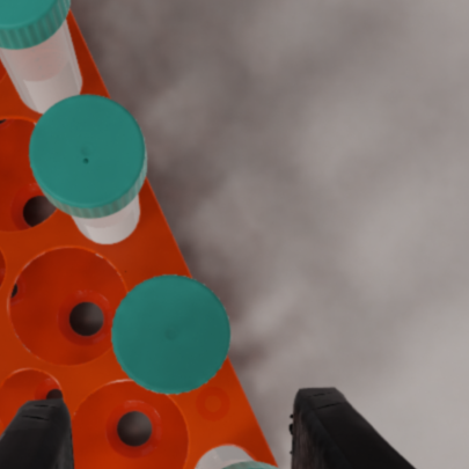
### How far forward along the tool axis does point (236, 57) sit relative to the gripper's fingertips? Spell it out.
One hundred eighty-two millimetres

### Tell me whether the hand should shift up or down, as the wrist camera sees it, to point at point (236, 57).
Up

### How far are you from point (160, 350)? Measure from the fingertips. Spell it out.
Thirty millimetres

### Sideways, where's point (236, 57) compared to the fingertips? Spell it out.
Right by twenty-five millimetres

